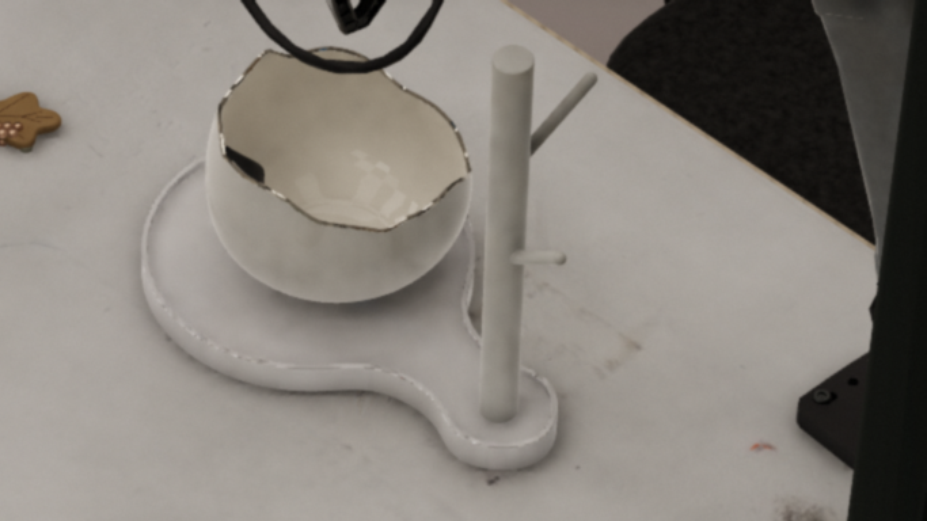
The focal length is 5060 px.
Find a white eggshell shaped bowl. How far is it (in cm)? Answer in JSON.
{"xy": [292, 189], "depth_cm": 260.7}
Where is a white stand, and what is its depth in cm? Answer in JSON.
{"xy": [482, 413], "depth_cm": 251.1}
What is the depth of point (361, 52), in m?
2.708
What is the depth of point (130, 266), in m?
2.602
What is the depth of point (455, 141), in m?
2.568
